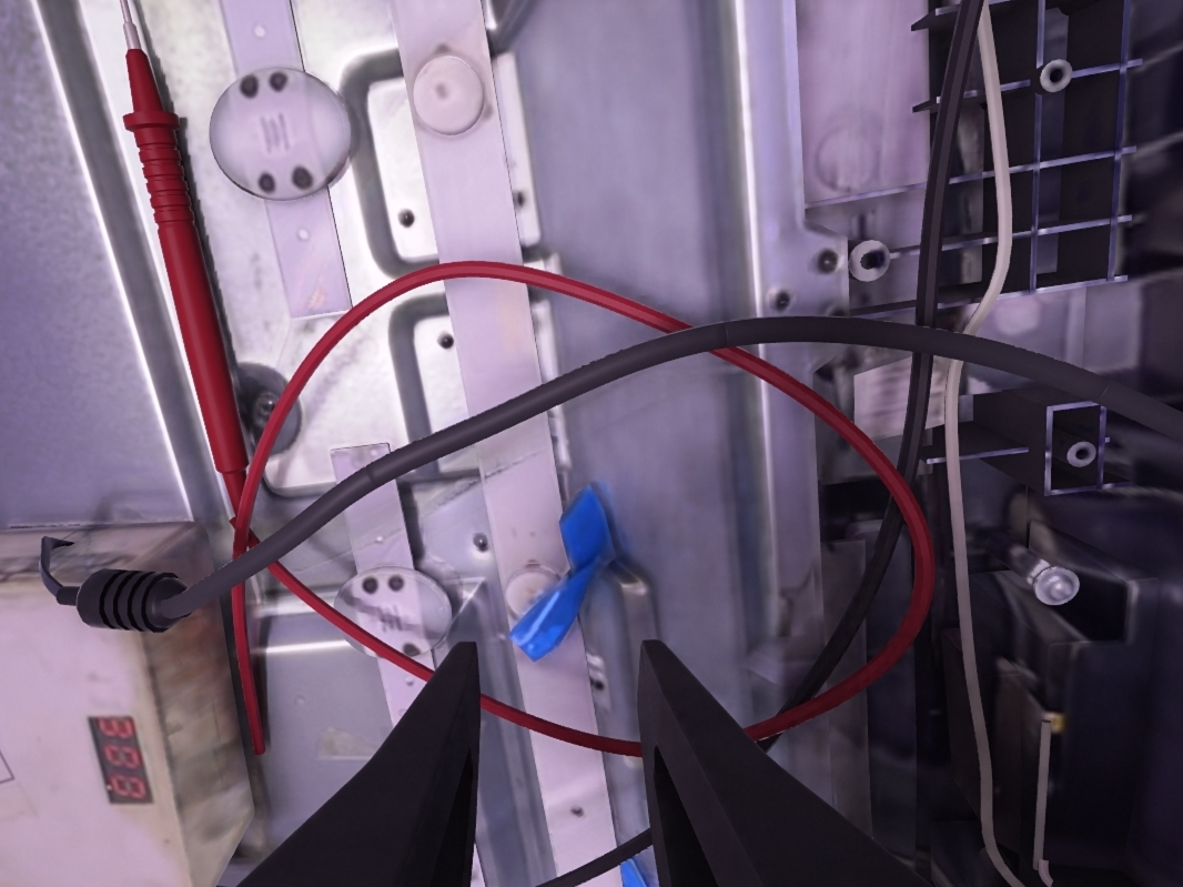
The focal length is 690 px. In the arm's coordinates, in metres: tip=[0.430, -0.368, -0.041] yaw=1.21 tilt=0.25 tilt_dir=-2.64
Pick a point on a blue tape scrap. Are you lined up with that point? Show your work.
Blue tape scrap: pixel (596, 545)
Spot straight below the gripper: (594, 535)
Gap right in the picture ≈ 0.001 m
Gap up in the picture ≈ -0.003 m
Picture right, in the arm's axes = (cos(yaw), sin(yaw)) = (cos(1.21), sin(1.21)) = (0.353, 0.936)
Picture up, in the arm's axes = (-sin(yaw), cos(yaw)) = (-0.936, 0.353)
Move = gap right * picture right + gap up * picture up = 0.001 * (0.353, 0.936) + (-0.003) * (-0.936, 0.353) = (0.003, 0.000) m
New position = tip + move = (0.430, -0.368) + (0.003, 0.000) = (0.433, -0.368) m
Distance to move = sqrt(0.003^2 + 0.000^2) = 0.003 m
Lined up (within 0.02 m)? 0.003 < 0.02, so yes
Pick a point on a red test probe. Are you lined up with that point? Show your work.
Red test probe: pixel (145, 129)
Spot straight below the gripper: (594, 535)
Gap right in the picture ≈ -0.090 m
Gap up in the picture ≈ 0.086 m
Picture right, in the arm's axes = (cos(yaw), sin(yaw)) = (cos(1.21), sin(1.21)) = (0.353, 0.936)
Picture up, in the arm's axes = (-sin(yaw), cos(yaw)) = (-0.936, 0.353)
Move = gap right * picture right + gap up * picture up = -0.090 * (0.353, 0.936) + 0.086 * (-0.936, 0.353) = (-0.112, -0.054) m
New position = tip + move = (0.430, -0.368) + (-0.112, -0.054) = (0.318, -0.422) m
Distance to move = sqrt((-0.112)^2 + (-0.054)^2) = 0.124 m
Lined up (within 0.02 m)? 0.124 >= 0.02, so no
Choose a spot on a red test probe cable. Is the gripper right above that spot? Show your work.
Red test probe cable: pixel (923, 566)
Spot straight below the gripper: (594, 535)
Gap right in the picture ≈ 0.059 m
Gap up in the picture ≈ 0.007 m, after correcting for the viewing angle (in raw pixels, the point is below the landing spot)
Picture right, in the arm's axes = (cos(yaw), sin(yaw)) = (cos(1.21), sin(1.21)) = (0.353, 0.936)
Picture up, in the arm's axes = (-sin(yaw), cos(yaw)) = (-0.936, 0.353)
Move = gap right * picture right + gap up * picture up = 0.059 * (0.353, 0.936) + 0.007 * (-0.936, 0.353) = (0.014, 0.058) m
New position = tip + move = (0.430, -0.368) + (0.014, 0.058) = (0.444, -0.310) m
Distance to move = sqrt(0.014^2 + 0.058^2) = 0.060 m
Lined up (within 0.02 m)? 0.060 >= 0.02, so no
